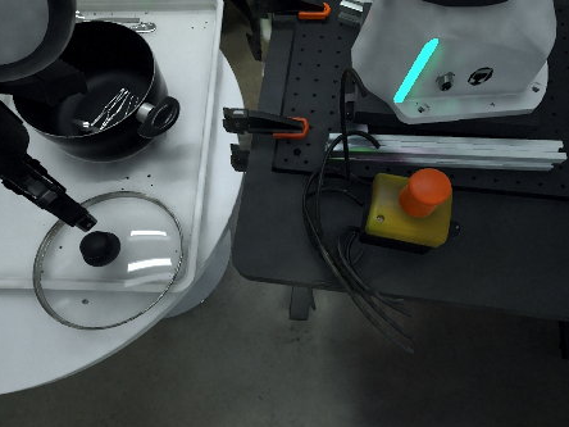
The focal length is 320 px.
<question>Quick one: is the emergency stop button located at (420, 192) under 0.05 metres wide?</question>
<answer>Yes</answer>
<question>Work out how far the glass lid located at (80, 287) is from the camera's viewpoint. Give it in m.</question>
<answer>0.483</answer>
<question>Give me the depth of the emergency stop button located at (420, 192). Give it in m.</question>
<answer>0.289</answer>
